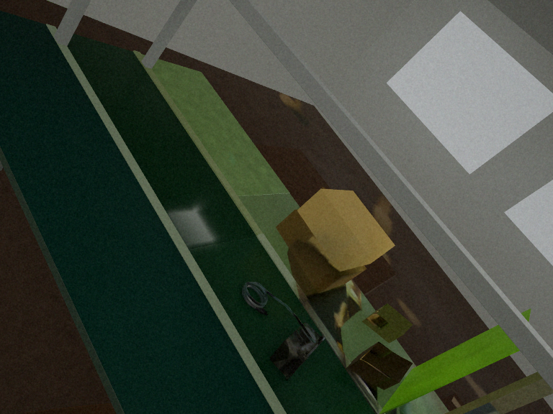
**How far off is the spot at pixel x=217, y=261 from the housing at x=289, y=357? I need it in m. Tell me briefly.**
That's roughly 0.39 metres.

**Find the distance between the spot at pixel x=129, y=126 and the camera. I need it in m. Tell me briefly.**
I'd estimate 1.59 metres.

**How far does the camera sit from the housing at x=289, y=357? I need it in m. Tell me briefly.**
1.26 metres.

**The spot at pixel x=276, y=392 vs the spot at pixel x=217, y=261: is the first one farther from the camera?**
No.

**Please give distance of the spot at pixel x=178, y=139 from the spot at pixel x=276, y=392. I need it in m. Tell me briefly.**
Looks like 1.06 metres.

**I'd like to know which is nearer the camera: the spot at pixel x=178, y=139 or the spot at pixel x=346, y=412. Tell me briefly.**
the spot at pixel x=346, y=412

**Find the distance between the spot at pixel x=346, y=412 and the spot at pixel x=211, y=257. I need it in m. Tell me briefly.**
They're about 0.65 metres apart.

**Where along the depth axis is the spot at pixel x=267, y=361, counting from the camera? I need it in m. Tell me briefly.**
That's 1.29 metres.

